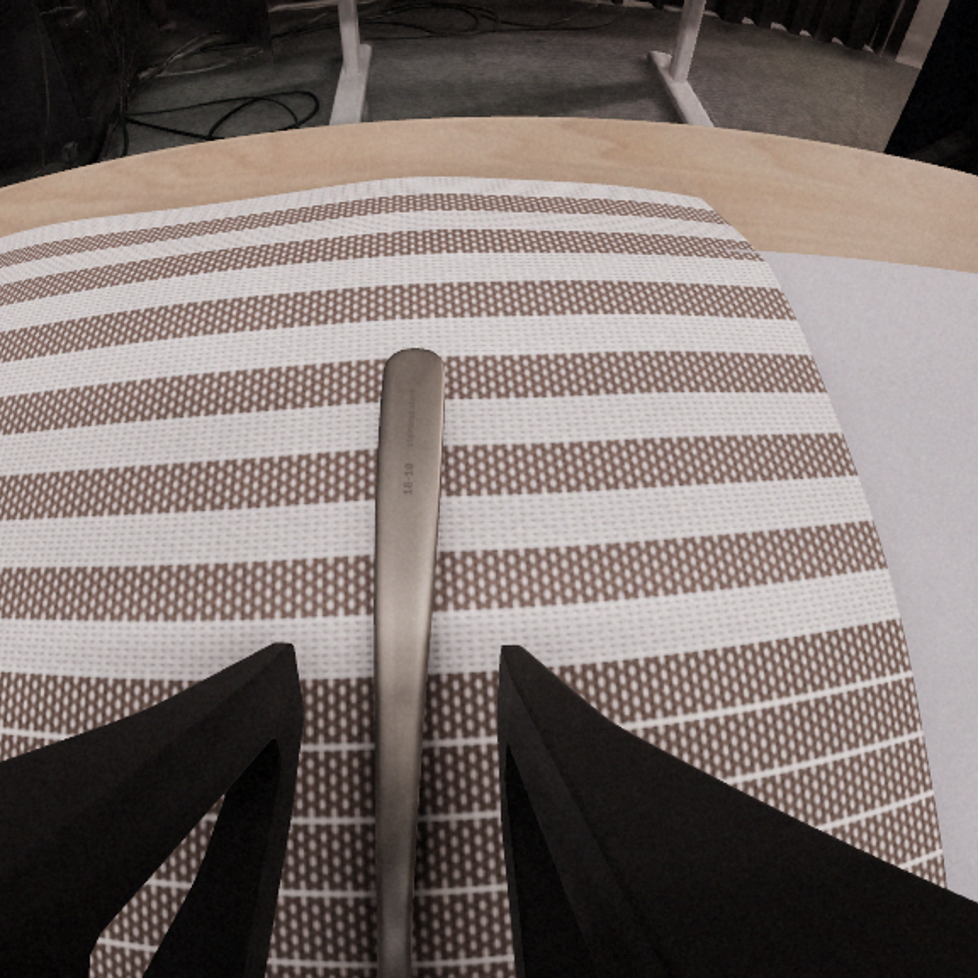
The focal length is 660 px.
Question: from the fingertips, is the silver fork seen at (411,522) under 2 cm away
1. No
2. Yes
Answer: 1.

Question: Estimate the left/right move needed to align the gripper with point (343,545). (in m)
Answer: Left: 0.012 m.

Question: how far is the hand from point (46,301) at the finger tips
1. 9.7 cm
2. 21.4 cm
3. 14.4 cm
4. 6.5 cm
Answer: 3.

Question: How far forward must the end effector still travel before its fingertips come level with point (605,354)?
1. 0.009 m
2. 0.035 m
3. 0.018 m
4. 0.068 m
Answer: 4.

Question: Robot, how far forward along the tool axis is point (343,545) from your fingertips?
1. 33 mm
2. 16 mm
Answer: 1.

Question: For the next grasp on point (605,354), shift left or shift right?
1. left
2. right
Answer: 2.

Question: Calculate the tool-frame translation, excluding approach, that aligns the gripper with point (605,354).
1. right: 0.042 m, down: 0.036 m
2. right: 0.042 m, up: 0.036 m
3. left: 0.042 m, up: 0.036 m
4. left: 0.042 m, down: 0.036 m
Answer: 2.

